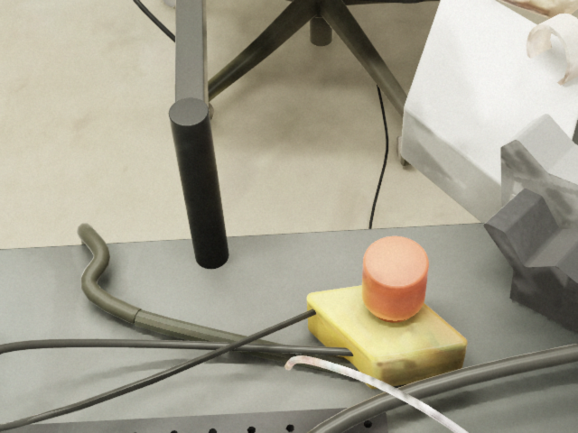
distance from camera to pixel (40, 64) (m) ... 2.077
camera range to pixel (345, 221) (m) ... 1.777
closer to camera (pixel (46, 30) vs pixel (249, 286)) ... pixel (249, 286)
pixel (471, 181) z-depth (m) ... 0.755
camera depth of pixel (142, 375) (m) ... 0.671
